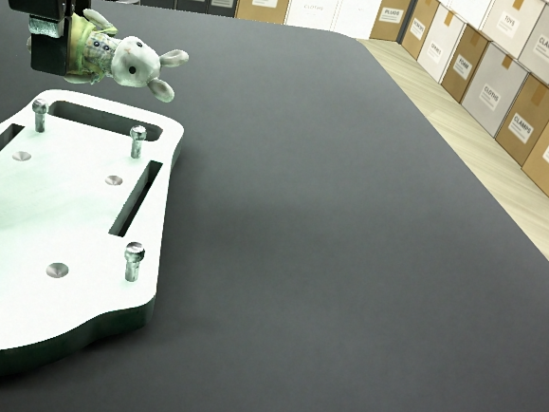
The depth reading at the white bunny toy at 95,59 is 36.6 cm.
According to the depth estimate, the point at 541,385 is 39.9 cm from the camera.
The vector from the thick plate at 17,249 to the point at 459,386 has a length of 29.1 cm.
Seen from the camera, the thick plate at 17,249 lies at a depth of 35.5 cm.
